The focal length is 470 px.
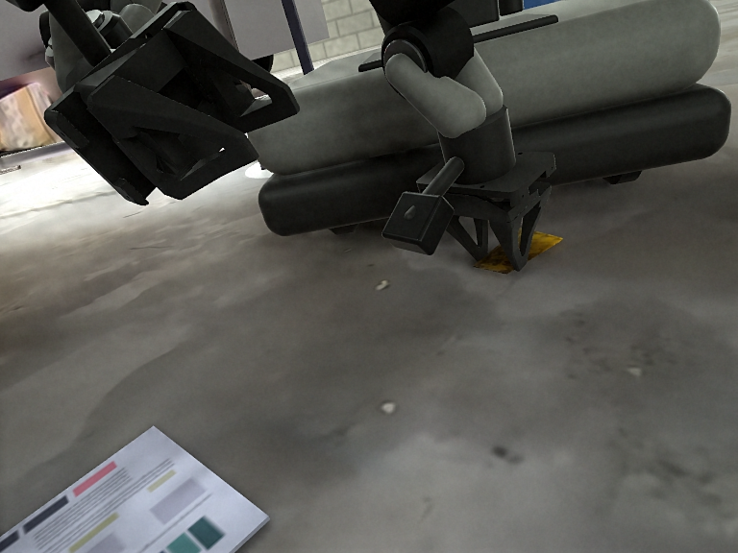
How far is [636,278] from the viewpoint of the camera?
0.386 meters

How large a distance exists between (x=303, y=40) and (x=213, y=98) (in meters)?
1.205

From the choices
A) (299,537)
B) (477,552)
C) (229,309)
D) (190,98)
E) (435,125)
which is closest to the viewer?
(477,552)

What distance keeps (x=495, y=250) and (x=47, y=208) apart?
4.359 feet

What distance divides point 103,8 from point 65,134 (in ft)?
0.570

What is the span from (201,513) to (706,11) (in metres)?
0.560

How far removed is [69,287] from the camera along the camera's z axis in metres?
0.695

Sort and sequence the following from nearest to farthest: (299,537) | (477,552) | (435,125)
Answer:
(477,552), (299,537), (435,125)

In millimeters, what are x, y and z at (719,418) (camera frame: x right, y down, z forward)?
(193, 78, 258)

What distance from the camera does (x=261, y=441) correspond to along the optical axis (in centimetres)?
32.6

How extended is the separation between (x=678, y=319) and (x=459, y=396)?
16.8 centimetres

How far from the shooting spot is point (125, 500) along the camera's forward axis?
0.303 metres

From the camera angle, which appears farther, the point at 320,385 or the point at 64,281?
the point at 64,281

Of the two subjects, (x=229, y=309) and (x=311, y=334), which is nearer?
(x=311, y=334)

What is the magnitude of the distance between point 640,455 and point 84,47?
1.203 ft

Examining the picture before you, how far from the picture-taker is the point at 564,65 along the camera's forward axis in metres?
0.431

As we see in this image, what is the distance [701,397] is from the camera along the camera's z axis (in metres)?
0.272

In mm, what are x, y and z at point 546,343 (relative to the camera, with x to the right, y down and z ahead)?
(131, 49, 344)

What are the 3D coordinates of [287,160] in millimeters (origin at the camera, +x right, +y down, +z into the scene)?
(-88, -125, 504)

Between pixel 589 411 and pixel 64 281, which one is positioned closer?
pixel 589 411

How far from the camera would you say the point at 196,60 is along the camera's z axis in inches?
9.58

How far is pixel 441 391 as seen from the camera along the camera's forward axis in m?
0.327

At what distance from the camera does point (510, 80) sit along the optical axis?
44.1 cm
